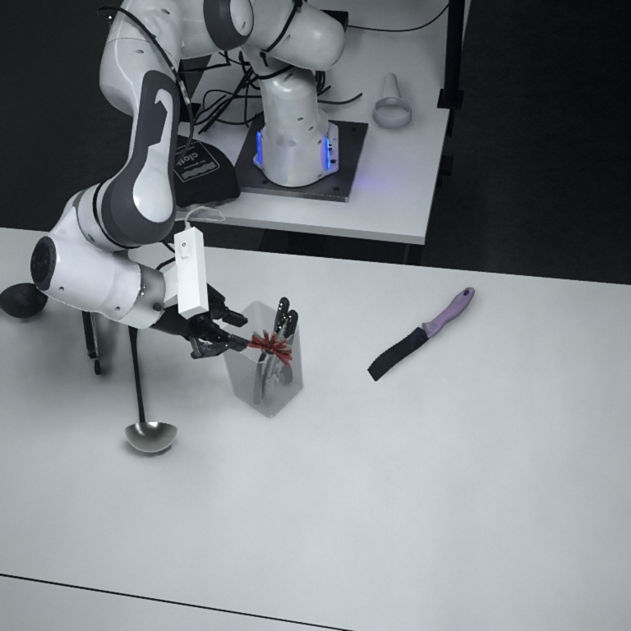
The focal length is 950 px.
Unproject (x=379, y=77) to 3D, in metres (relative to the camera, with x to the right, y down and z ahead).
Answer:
(0.154, -0.567, 2.259)

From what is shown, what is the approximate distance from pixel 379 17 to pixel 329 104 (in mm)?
377

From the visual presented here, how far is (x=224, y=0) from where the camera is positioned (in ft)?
4.68

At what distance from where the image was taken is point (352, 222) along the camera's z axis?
76.43 inches

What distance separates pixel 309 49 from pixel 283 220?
1.240ft

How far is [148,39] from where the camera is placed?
135.2 centimetres

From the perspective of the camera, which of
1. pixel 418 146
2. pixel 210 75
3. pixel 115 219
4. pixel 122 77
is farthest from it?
pixel 210 75

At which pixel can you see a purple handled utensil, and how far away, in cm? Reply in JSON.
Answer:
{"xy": [417, 333], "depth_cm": 174.8}

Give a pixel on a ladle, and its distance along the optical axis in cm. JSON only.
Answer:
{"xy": [151, 432], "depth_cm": 155.4}

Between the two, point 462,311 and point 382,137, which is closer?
point 462,311

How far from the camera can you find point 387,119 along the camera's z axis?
211.0 cm

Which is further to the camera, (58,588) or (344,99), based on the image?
(344,99)

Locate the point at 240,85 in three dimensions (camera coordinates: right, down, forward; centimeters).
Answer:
(-16.1, -49.3, 202.6)

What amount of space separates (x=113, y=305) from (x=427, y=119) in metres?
1.09

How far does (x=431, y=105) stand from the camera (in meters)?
2.18

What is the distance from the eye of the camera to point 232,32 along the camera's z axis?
144.5 centimetres

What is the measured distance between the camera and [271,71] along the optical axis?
183.4 cm

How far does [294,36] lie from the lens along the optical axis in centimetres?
169.6

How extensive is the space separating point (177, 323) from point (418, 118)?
1.01m
